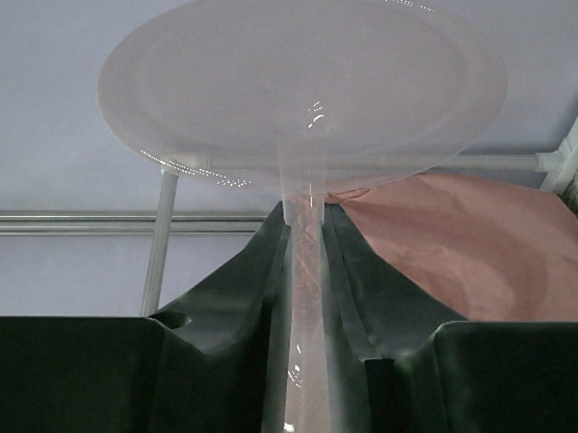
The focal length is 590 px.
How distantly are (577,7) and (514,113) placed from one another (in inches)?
6.32

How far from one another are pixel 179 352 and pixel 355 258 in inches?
2.72

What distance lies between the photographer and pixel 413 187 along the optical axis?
0.75m

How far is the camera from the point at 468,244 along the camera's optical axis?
0.69 metres

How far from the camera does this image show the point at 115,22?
0.64 meters

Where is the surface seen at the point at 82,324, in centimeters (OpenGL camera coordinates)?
(-1.2, -0.6, -3.5)

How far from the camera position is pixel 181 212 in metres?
0.93

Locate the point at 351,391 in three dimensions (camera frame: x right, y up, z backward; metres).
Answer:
(0.007, -0.020, -0.068)

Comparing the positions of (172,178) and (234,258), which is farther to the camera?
(172,178)

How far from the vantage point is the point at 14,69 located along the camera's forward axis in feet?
2.27

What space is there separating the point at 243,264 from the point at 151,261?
60.8cm

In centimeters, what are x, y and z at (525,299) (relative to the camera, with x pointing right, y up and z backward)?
(26.2, -9.2, -64.8)

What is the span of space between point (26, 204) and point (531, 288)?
0.74m

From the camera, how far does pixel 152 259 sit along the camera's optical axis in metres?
0.69

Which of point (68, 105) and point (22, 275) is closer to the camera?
point (68, 105)

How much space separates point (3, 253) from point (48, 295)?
0.362 feet

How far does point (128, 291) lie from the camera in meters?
0.90

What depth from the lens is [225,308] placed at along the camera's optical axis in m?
0.08

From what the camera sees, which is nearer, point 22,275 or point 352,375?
point 352,375

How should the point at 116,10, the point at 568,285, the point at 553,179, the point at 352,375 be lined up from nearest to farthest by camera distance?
the point at 352,375 → the point at 116,10 → the point at 568,285 → the point at 553,179

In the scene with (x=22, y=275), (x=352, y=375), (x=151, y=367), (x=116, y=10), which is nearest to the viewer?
(x=151, y=367)

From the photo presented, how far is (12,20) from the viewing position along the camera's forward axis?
637 millimetres

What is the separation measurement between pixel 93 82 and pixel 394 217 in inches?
15.65
